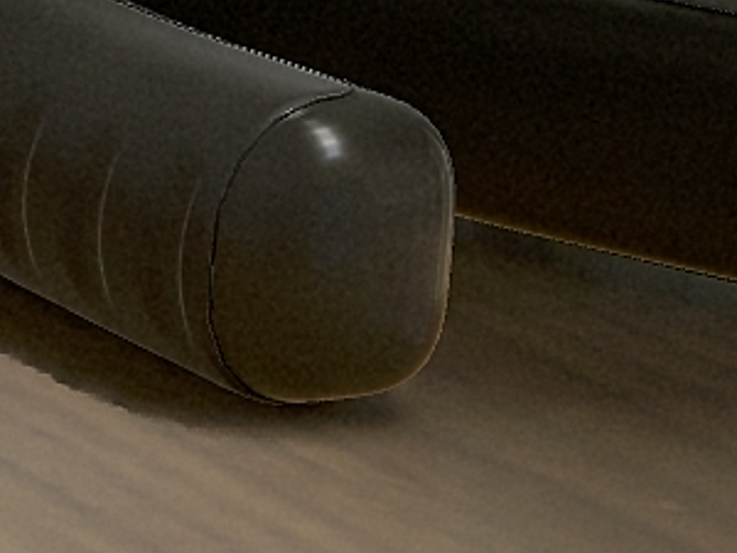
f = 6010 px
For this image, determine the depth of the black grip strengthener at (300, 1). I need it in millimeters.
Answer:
479mm
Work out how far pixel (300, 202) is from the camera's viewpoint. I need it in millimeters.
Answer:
408mm
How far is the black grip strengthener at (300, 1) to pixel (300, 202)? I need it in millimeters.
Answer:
73mm
